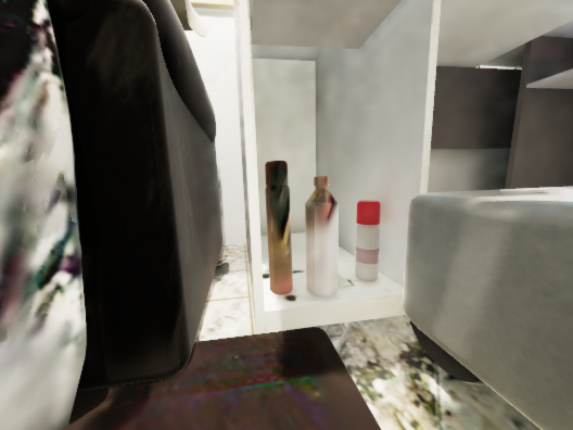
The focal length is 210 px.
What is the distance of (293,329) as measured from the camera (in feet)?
1.366

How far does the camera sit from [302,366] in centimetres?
32.4

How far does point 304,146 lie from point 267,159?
17.6cm

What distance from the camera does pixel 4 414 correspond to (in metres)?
0.195

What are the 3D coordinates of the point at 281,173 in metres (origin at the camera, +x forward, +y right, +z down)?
(0.417, -0.015, -0.083)

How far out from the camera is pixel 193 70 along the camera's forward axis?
0.379 metres

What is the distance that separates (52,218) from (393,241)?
1.923ft

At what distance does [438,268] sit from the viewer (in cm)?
29.6

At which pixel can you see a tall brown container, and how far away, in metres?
(272, 194), 0.420 metres

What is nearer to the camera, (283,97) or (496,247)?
(496,247)

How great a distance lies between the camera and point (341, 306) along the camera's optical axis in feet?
1.425

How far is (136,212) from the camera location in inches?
9.65

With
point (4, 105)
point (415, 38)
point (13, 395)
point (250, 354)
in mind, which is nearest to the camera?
point (4, 105)

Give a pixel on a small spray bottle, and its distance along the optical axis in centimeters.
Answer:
(368, 244), 50.1 centimeters

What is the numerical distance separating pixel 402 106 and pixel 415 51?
94 mm

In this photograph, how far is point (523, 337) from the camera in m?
0.216

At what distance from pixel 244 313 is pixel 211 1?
3.678ft

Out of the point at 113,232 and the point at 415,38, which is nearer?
the point at 113,232

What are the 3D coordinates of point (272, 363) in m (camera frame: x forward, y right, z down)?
(0.327, -0.025, 0.231)
